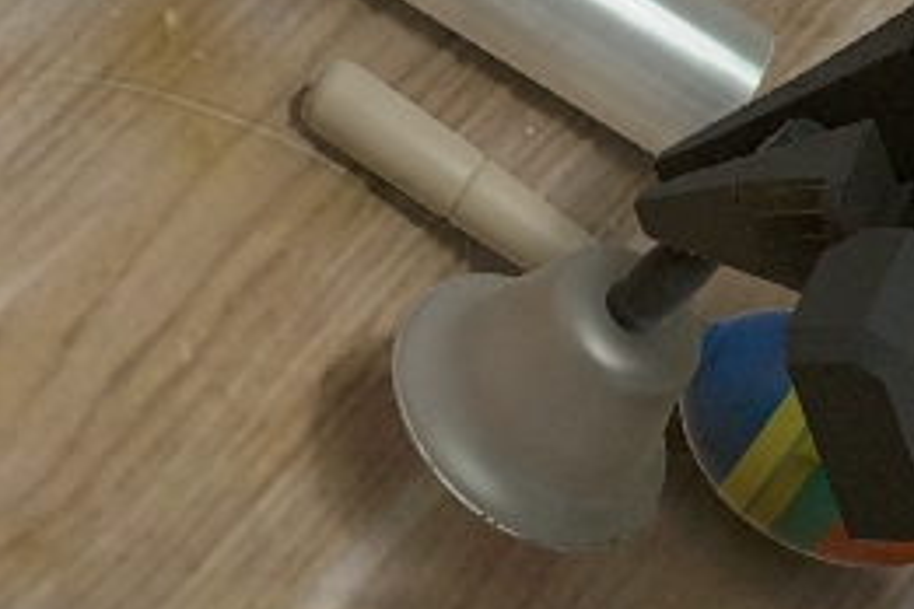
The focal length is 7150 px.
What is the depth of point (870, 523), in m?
1.561
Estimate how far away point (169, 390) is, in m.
1.715
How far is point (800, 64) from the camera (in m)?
1.887
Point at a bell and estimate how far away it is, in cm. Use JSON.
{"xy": [548, 358], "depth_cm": 167.2}
